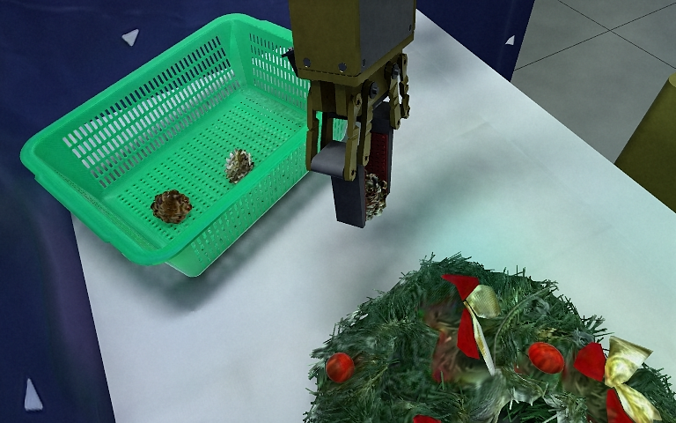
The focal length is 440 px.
what is distance of the green plastic basket @ (59, 163) to the camera
A rough figure will do.
Roughly 52 centimetres from the viewpoint.
how far between the frosted pine cone @ (241, 169) and the red berry @ (552, 365)
A rough figure will do.
I'd say 40 centimetres.
Can you estimate how far the point at (631, 259) is from the green plastic basket @ (59, 163)? A rough figure will do.
Just about 66 centimetres.
What is the depth value of the frosted pine cone @ (241, 169)? A rough figure will do.
56 centimetres or so.
Which sits in front relative to the camera, the red berry @ (552, 365) or the point at (620, 255)?
Should be the red berry @ (552, 365).
The brown pine cone @ (167, 211) is less than 100 centimetres from camera, true? Reply YES or NO.
YES
